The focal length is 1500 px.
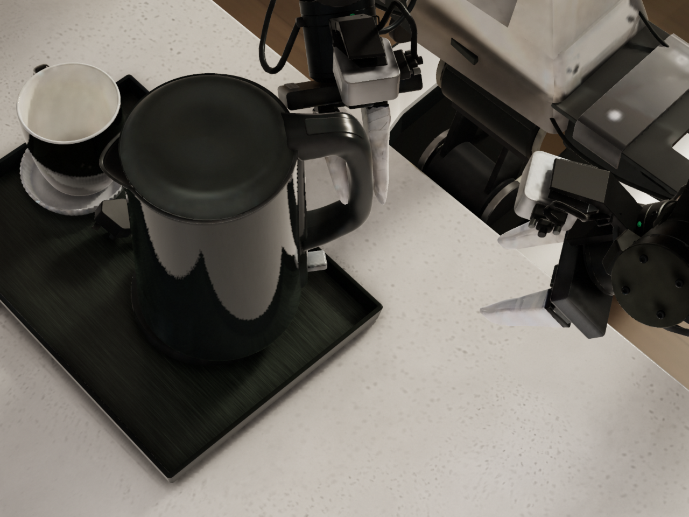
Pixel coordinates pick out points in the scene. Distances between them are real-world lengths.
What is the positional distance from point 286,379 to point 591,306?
0.310 metres

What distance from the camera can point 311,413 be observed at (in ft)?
4.166

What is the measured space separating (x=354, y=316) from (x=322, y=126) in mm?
249

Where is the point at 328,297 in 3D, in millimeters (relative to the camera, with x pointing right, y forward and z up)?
(-14, 1327, -34)

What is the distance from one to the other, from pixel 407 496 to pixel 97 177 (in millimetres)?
399

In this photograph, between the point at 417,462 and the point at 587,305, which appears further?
the point at 417,462

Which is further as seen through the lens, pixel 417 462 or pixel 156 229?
pixel 417 462

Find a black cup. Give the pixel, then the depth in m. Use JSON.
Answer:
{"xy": [76, 108], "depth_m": 1.384}

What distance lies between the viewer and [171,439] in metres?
1.250

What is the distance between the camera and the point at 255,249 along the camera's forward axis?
1135 mm

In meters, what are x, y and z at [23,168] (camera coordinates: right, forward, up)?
(-0.295, 1.381, 0.083)

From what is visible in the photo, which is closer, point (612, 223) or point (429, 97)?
point (612, 223)

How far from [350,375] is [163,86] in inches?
12.32

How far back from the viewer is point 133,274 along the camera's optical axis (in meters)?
1.336

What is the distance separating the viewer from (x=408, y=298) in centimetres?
133.3

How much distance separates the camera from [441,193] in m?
1.395

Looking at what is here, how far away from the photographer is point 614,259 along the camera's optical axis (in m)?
0.962

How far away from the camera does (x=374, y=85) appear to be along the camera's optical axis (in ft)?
3.534

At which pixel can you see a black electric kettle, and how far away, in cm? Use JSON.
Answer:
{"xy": [201, 257], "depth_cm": 112.5}
